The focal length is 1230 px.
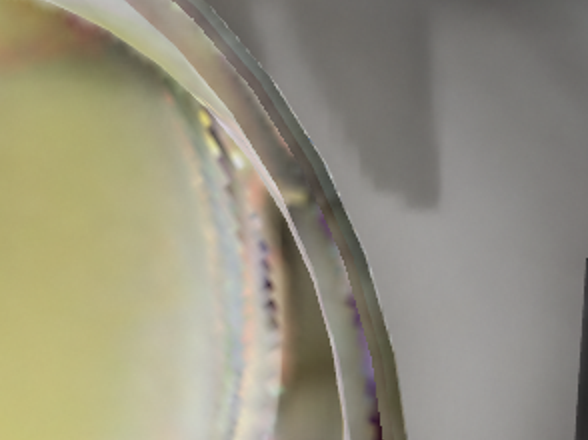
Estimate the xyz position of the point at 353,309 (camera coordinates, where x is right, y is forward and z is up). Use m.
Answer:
(0.005, 0.098, -0.007)

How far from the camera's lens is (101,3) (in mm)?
116

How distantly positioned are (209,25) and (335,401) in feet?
0.130

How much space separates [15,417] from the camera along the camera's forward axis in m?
0.128

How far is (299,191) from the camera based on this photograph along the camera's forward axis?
0.100 m

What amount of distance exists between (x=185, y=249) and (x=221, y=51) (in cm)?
2.9

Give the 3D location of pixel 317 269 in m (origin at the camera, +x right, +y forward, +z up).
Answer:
(0.002, 0.100, -0.004)

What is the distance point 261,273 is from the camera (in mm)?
122

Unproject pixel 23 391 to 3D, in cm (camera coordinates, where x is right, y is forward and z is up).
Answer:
(-2.9, 12.8, -1.8)

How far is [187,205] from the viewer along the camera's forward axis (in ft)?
0.409

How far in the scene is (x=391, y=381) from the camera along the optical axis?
0.095m

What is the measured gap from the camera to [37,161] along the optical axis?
12.9 cm

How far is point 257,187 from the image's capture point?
12.3 centimetres

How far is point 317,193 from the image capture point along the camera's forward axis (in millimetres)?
98
